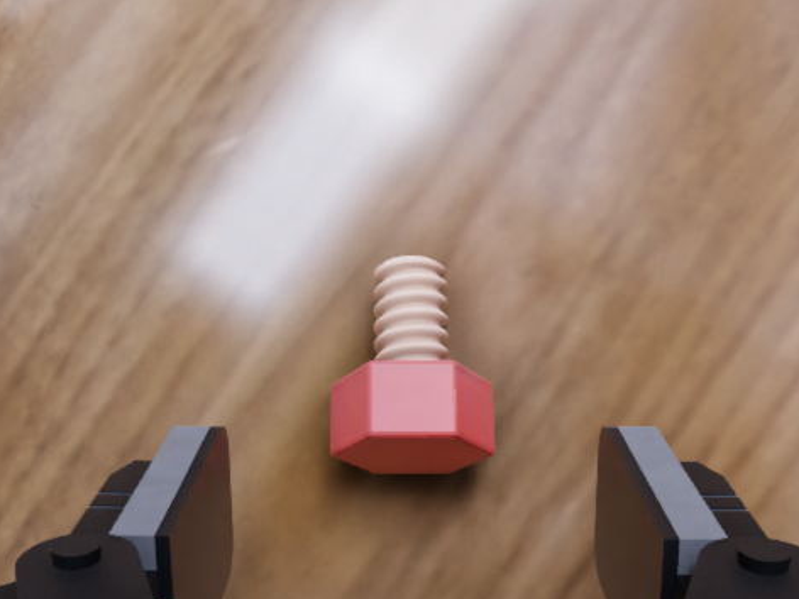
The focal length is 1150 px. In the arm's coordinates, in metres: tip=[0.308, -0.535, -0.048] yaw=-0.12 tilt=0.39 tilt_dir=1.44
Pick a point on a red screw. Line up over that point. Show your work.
Red screw: at (398, 420)
Going straight down, the gripper lands at: (410, 496)
Error right in the picture ≈ -0.002 m
Error up in the picture ≈ 0.011 m
Picture right, in the arm's axes = (cos(yaw), sin(yaw)) = (cos(-0.12), sin(-0.12)) = (0.993, -0.120)
Picture up, in the arm's axes = (-sin(yaw), cos(yaw)) = (0.120, 0.993)
Move = error right × picture right + error up × picture up = -0.002 × (0.993, -0.120) + 0.011 × (0.120, 0.993) = (-0.001, 0.011) m
Goal = tip + move = (0.308, -0.535) + (-0.001, 0.011) = (0.307, -0.524) m
Distance to move = √((-0.001)² + 0.011²) = 0.011 m
Lined up already (within 0.02 m)? 0.011 < 0.02, so yes
